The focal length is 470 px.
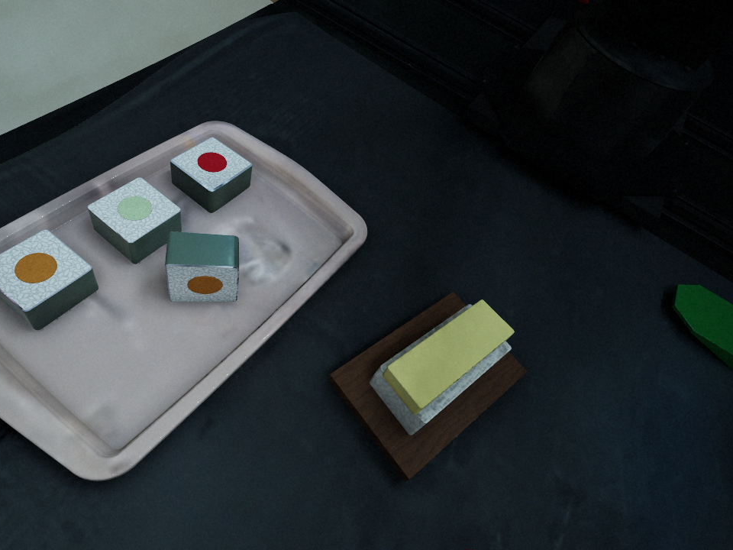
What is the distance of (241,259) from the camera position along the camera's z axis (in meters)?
0.29

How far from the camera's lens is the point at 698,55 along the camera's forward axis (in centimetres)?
38.6

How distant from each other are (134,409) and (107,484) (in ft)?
0.11

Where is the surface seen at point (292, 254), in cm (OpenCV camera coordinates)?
(-4.8, -1.3, 30.6)

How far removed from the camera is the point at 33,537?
0.19 meters

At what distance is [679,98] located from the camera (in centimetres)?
38.3

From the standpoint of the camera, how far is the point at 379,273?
0.32 metres

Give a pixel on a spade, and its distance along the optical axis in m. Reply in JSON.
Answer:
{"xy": [720, 327], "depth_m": 0.364}

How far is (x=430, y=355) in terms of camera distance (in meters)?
0.24

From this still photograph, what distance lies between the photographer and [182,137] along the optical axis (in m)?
0.32

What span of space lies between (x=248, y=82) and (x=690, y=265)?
40.5 cm

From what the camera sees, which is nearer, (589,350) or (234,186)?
(234,186)

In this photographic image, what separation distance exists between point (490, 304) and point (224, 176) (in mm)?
198

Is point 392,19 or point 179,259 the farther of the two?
point 392,19

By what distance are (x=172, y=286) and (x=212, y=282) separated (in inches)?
0.84

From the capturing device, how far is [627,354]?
1.118 ft

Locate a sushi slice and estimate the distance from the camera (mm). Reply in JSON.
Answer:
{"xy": [33, 292], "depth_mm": 224}

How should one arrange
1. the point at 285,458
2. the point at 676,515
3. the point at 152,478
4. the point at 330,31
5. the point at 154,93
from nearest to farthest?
the point at 152,478 → the point at 285,458 → the point at 676,515 → the point at 154,93 → the point at 330,31

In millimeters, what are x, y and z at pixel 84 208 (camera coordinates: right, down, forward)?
(-172, -41, 279)
